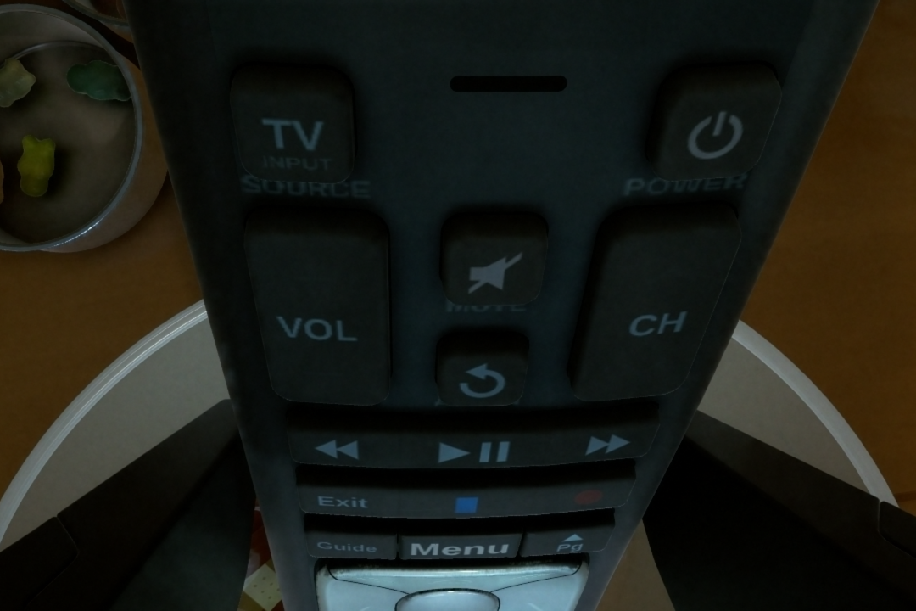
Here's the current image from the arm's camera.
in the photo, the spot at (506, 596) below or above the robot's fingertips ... below
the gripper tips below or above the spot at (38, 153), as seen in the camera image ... below
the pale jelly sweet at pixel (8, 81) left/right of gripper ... left
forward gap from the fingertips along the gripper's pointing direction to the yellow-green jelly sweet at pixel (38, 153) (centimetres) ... 14
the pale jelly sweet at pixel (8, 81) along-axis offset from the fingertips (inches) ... 6
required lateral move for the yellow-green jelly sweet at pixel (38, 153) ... left
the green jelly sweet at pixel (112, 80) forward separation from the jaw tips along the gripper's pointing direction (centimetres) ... 14
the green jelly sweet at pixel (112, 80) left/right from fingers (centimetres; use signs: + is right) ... -8
